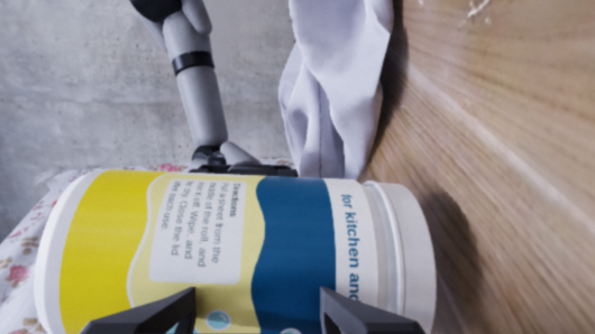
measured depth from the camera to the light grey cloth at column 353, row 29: 37 cm
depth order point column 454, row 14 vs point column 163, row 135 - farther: point column 163, row 135
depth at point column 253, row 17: 118 cm
